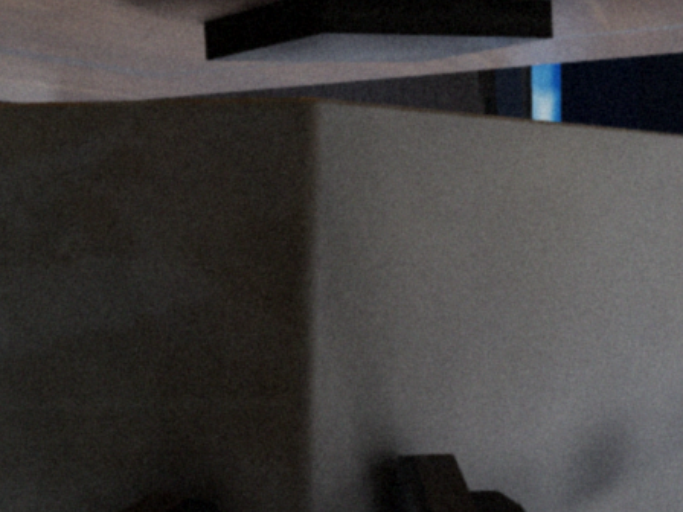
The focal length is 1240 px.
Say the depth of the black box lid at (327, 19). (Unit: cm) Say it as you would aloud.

sixty-one centimetres

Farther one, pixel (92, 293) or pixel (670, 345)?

pixel (670, 345)

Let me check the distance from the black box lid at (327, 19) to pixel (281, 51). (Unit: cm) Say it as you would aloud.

seven centimetres

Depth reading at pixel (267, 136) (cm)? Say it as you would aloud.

fourteen centimetres

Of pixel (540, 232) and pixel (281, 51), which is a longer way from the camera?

pixel (281, 51)

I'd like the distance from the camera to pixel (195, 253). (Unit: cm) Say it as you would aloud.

fifteen centimetres

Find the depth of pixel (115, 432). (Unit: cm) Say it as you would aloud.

fifteen centimetres

